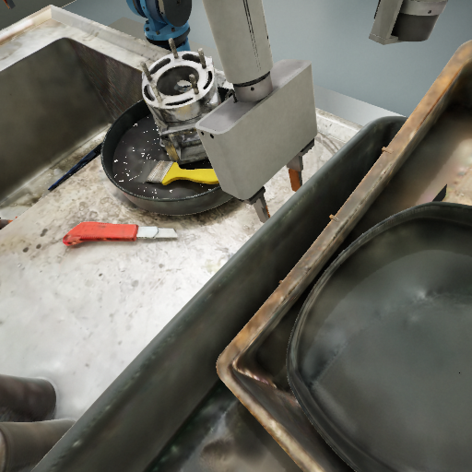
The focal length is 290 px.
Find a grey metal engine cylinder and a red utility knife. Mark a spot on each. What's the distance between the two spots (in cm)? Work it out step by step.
Grey metal engine cylinder: at (177, 111), depth ≈ 43.0 cm
Red utility knife: at (81, 233), depth ≈ 45.1 cm
Difference across the image ≈ 23.6 cm
Depth difference = 45.1 - 43.0 = 2.1 cm
Straight-line distance = sqrt(difference across the image^2 + depth difference^2) = sqrt(23.6^2 + 2.1^2) = 23.7 cm
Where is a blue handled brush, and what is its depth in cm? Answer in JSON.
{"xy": [92, 153], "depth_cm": 97.5}
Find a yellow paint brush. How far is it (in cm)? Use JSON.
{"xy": [167, 172], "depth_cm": 46.8}
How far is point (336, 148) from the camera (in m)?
0.503
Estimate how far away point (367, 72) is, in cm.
192.2
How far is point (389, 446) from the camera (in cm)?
26.1
